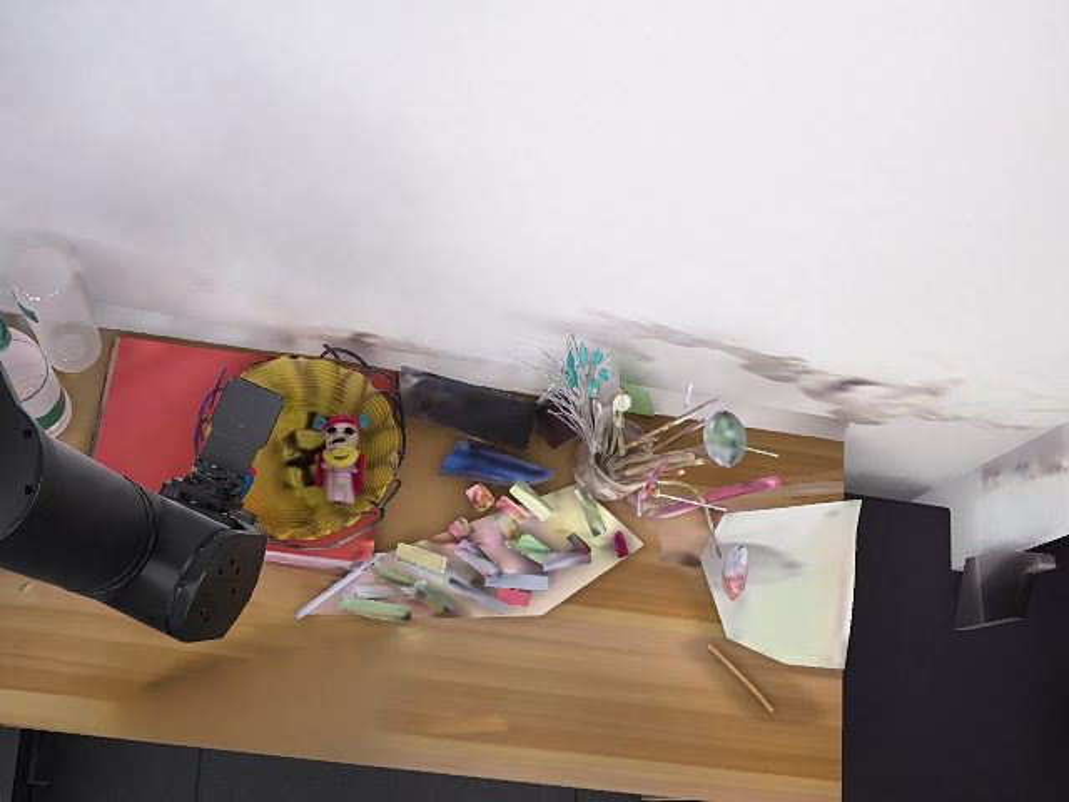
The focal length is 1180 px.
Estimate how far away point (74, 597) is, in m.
1.177
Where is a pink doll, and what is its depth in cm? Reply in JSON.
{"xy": [336, 436], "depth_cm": 121.9}
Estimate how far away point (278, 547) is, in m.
1.215
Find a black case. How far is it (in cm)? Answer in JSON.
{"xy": [461, 406], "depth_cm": 126.4}
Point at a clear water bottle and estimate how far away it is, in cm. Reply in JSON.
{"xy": [75, 340], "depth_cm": 117.5}
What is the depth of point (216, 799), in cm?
182.7
